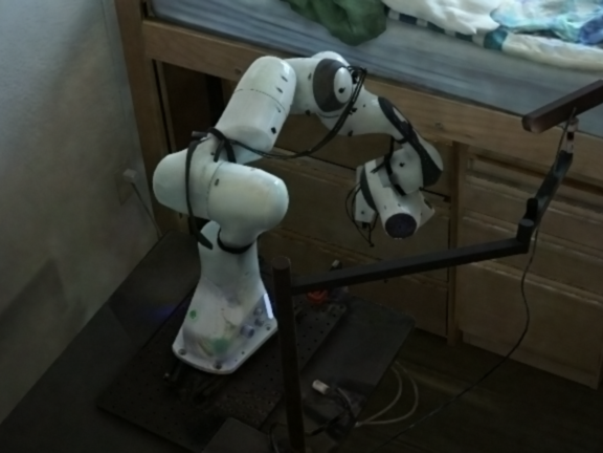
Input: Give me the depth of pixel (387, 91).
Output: 2.81m
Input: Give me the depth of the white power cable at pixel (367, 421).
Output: 3.27m
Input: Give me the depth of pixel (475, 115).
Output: 2.73m
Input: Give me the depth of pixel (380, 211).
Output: 2.78m
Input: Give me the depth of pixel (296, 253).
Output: 3.51m
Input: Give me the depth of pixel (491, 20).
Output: 2.62m
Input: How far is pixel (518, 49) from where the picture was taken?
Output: 2.59m
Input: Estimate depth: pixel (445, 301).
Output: 3.34m
